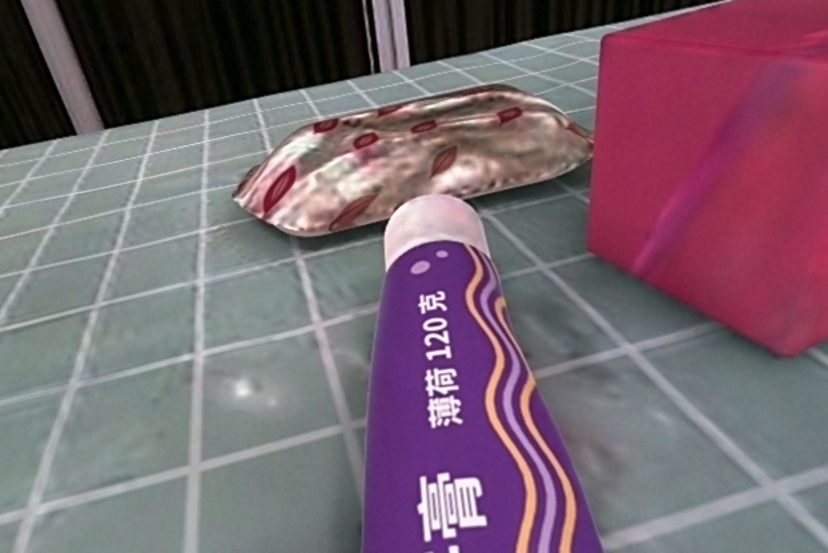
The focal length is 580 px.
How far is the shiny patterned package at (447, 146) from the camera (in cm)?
24.6
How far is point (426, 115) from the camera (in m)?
0.253
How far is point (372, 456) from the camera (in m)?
0.115
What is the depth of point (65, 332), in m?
0.207
